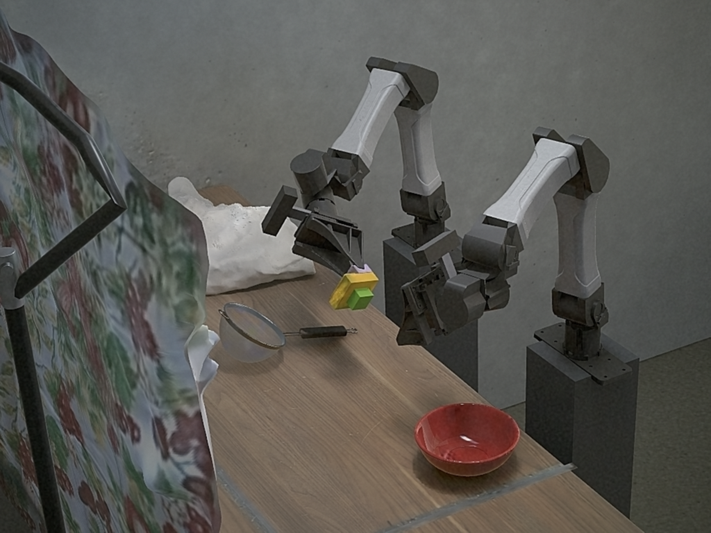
estimated width of the red bowl: 16 cm
d(the red bowl @ <478, 435>, the strainer @ <260, 334>): 49 cm
